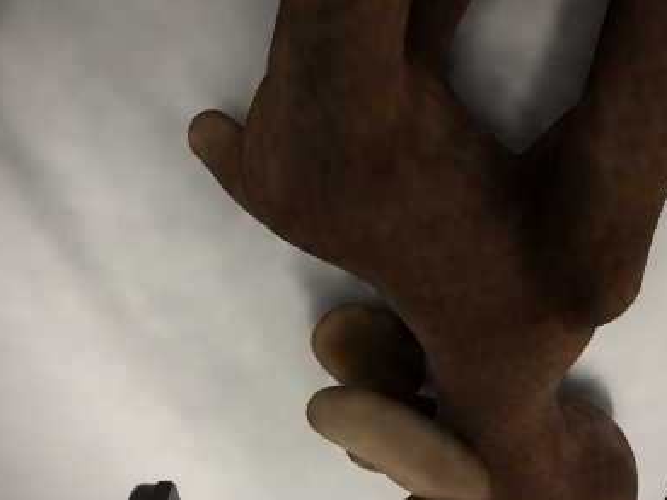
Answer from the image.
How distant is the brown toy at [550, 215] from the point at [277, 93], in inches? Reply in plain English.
That's roughly 2.6 inches.

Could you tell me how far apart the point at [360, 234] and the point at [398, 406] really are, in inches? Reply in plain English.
The distance is about 2.3 inches.

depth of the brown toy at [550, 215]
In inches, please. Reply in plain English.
6.1 inches, roughly.

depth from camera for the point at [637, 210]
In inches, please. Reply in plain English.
Somewhere near 5.6 inches.

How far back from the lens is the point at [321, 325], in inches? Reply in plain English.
It's roughly 8.6 inches from the lens.

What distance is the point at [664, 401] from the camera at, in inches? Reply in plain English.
It's about 9.5 inches away.

